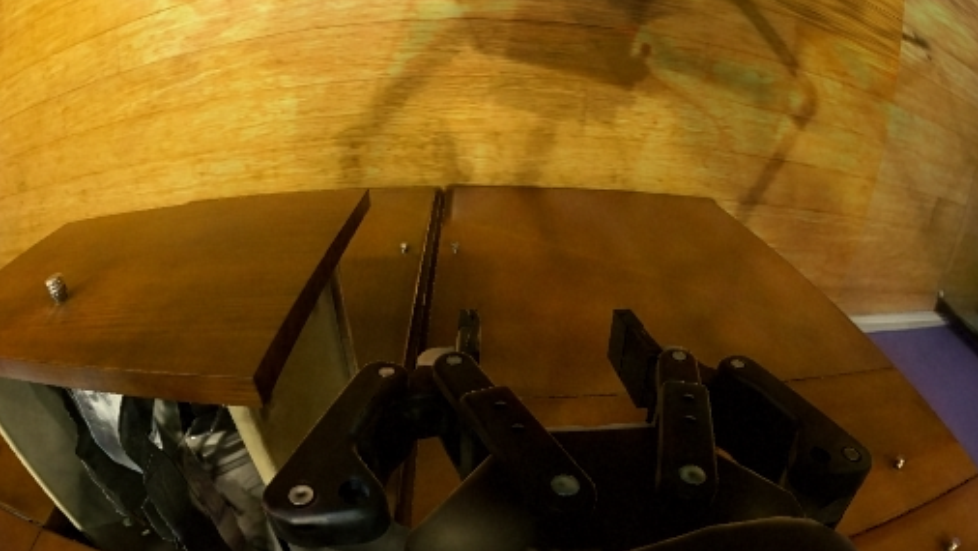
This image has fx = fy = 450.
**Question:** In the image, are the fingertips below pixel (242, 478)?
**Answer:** No

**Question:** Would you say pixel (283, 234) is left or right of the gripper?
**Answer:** Left

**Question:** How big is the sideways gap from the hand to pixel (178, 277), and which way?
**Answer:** Left by 19.3 cm

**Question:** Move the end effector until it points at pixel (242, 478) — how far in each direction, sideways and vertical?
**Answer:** Left by 18.9 cm, then down by 14.0 cm

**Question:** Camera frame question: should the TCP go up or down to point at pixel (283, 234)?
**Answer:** Up

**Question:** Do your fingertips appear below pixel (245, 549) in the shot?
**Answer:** No

